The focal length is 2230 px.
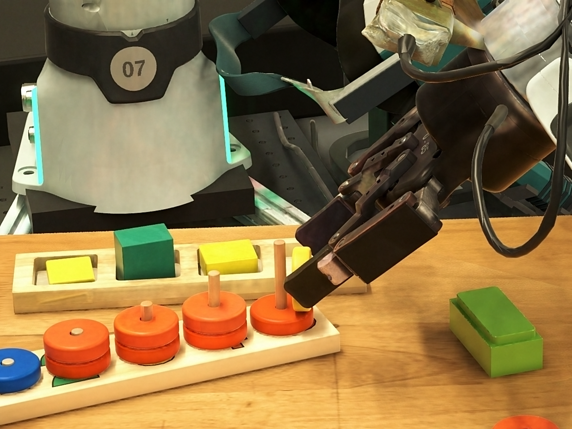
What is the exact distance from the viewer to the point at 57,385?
123.4 centimetres

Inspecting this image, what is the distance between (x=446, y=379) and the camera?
1253 millimetres

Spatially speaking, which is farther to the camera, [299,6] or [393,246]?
[299,6]

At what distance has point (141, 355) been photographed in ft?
4.09

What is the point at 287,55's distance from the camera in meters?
1.93

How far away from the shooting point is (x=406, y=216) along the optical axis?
1186 mm

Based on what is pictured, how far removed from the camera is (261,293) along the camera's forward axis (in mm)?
1346

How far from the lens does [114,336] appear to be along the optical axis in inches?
50.54

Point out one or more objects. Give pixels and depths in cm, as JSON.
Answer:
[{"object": "orange disc", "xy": [131, 334], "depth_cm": 124.4}, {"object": "green brick", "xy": [475, 311], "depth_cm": 127.3}]

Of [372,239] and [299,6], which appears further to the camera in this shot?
[299,6]

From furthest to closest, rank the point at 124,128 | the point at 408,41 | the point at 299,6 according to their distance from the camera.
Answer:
the point at 299,6 → the point at 124,128 → the point at 408,41

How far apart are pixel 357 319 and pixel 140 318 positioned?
13.9cm

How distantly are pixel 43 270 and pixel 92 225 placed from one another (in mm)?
296

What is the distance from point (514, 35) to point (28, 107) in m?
0.62

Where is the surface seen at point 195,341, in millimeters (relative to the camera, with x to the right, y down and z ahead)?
(-51, 72, 1265)

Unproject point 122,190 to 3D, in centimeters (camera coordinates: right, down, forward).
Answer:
(-12.2, -1.8, 166.4)

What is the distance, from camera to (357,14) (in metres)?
1.65

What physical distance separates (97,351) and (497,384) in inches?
8.81
